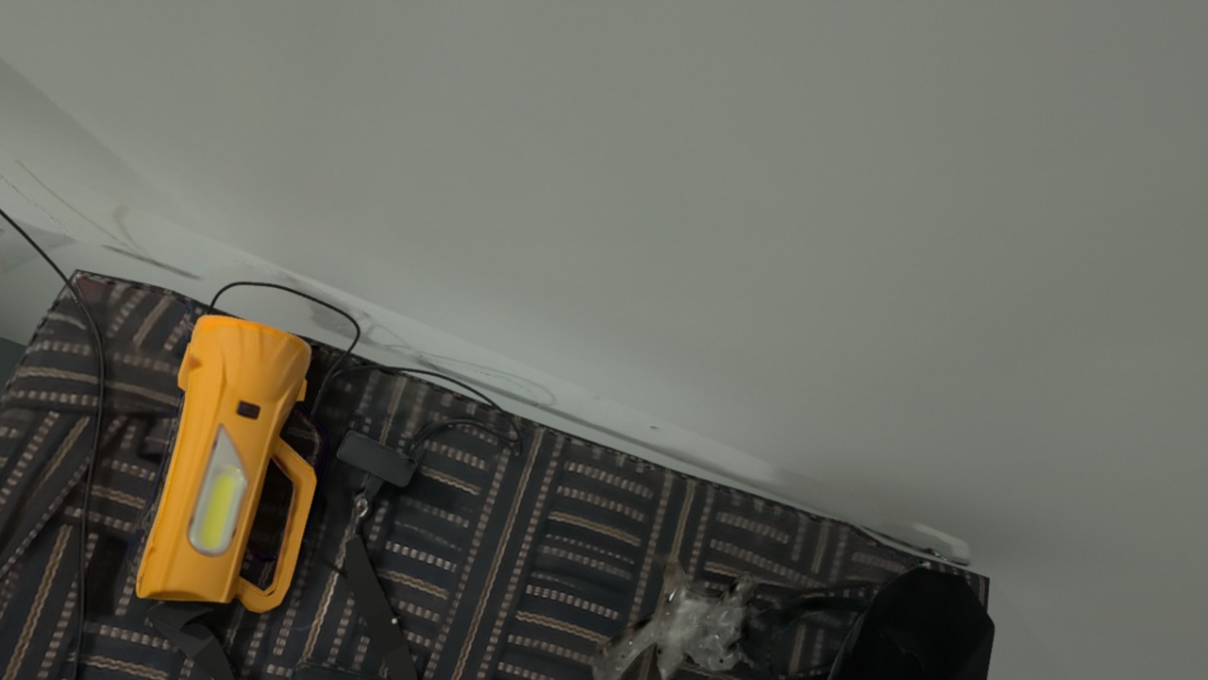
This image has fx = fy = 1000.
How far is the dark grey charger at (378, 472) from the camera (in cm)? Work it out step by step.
Actual size ≈ 6.5 cm
Edges: (337, 453), (405, 485)
Size in pixels = √((405 - 337)² + (485 - 453)²) = 75 px
Depth = focal length × actual size / size in pixels = 1000 × 6.5 / 75 = 86.7 cm
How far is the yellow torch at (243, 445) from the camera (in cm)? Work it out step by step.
Actual size ≈ 22.1 cm
Edges: (211, 601), (268, 326)
Size in pixels = √((268 - 211)² + (601 - 326)²) = 281 px
Depth = focal length × actual size / size in pixels = 1000 × 22.1 / 281 = 78.6 cm
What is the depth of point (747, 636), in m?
0.954
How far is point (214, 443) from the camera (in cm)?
79.4
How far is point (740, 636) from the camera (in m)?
0.942
